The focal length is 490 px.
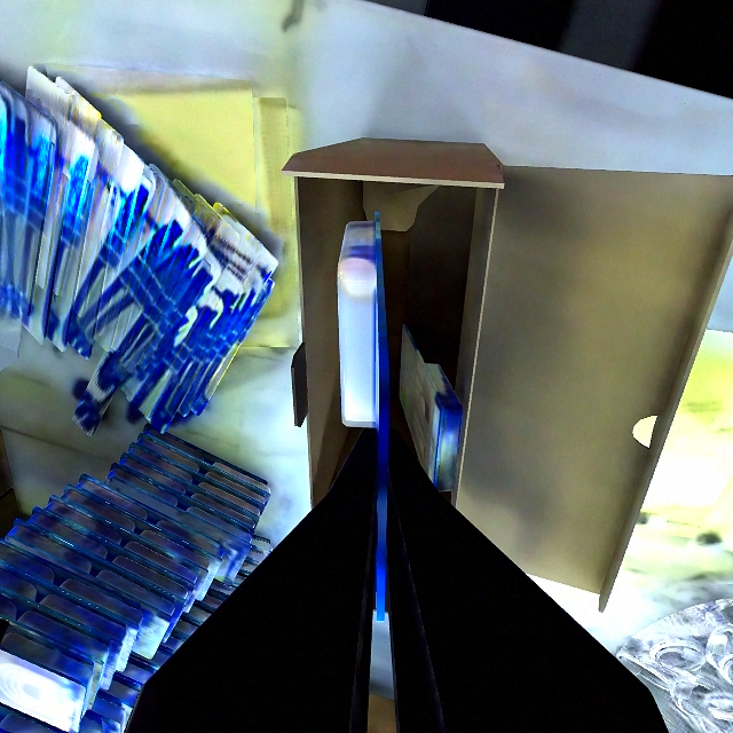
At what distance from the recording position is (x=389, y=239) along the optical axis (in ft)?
1.24

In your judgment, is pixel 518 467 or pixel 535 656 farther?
pixel 518 467

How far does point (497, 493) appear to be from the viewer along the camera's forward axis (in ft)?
0.84

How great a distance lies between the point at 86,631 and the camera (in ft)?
1.15

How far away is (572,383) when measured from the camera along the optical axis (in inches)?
8.55

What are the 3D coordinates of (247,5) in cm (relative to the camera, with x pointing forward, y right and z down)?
(32.6, -7.9, -24.1)

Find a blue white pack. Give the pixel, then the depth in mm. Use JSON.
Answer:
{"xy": [370, 406], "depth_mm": 171}

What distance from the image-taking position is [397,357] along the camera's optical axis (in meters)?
0.42

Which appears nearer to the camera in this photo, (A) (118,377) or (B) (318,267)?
(B) (318,267)

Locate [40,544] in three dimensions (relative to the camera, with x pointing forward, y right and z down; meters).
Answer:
(0.384, -0.256, 0.140)

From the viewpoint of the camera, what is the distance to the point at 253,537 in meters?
0.56

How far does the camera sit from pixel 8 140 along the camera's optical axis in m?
0.39

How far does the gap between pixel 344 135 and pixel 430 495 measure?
331 millimetres

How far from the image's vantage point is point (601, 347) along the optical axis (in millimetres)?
206

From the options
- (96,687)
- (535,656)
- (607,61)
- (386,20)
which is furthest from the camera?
(607,61)

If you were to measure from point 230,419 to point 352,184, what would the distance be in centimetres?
27.4

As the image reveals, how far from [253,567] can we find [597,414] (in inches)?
16.88

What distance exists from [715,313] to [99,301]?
489 millimetres
